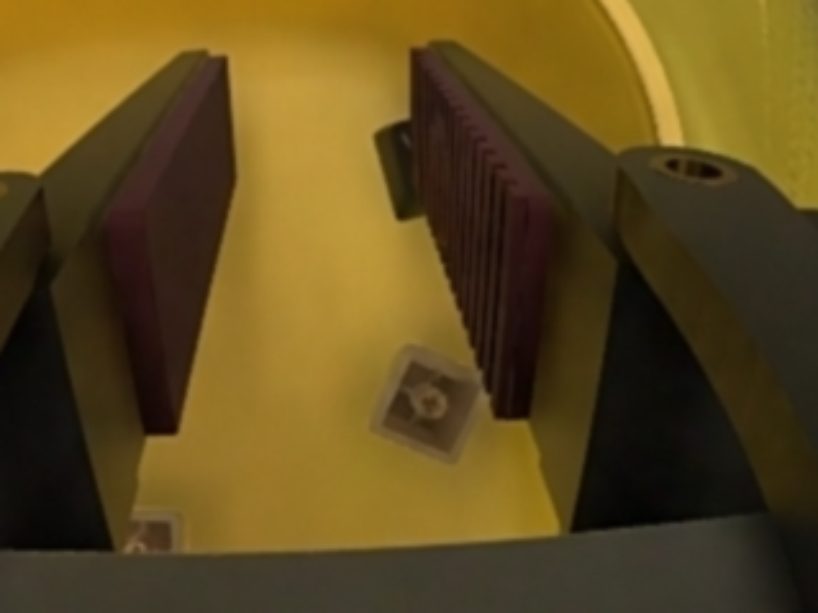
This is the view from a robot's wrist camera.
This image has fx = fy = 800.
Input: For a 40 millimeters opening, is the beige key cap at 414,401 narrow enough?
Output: Yep.
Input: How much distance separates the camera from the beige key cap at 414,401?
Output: Around 146 millimeters.
